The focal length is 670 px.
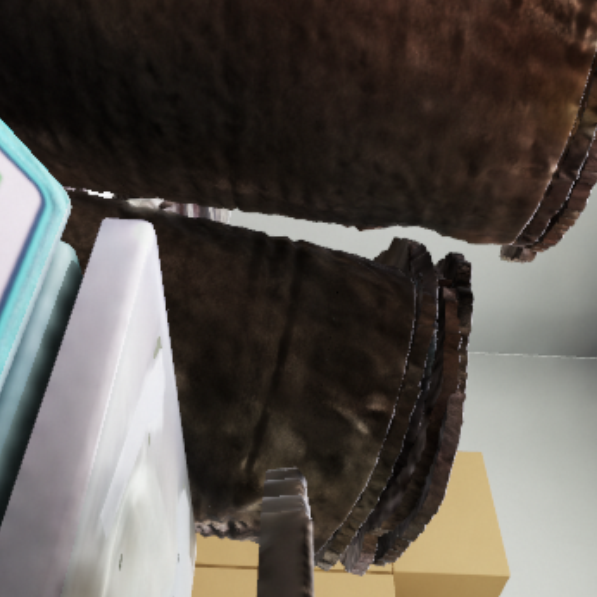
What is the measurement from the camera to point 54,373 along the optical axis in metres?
0.176

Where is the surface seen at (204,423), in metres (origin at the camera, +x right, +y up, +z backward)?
(-0.048, -0.064, -0.336)

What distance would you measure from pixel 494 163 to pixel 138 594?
0.250 meters

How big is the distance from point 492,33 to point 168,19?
14.7 cm

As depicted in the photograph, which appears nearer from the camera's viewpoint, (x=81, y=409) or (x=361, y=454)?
(x=81, y=409)

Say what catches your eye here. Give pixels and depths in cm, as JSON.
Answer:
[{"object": "dark brown cylinder", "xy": [263, 394], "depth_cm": 33.9}]

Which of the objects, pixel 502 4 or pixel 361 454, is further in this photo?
pixel 361 454

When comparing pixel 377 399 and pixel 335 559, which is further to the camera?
pixel 335 559

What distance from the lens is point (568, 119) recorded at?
31.6 centimetres

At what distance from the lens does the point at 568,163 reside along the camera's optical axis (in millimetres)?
326

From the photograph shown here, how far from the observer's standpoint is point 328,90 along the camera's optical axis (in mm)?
327

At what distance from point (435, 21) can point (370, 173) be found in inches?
2.95

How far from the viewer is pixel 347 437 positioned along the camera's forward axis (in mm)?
341

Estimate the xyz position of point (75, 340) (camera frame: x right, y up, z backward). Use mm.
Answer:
(-62, -12, -185)

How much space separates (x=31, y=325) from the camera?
7.30 inches

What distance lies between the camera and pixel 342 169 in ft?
1.166

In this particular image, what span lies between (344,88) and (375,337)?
0.123 metres

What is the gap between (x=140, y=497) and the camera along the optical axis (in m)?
0.225
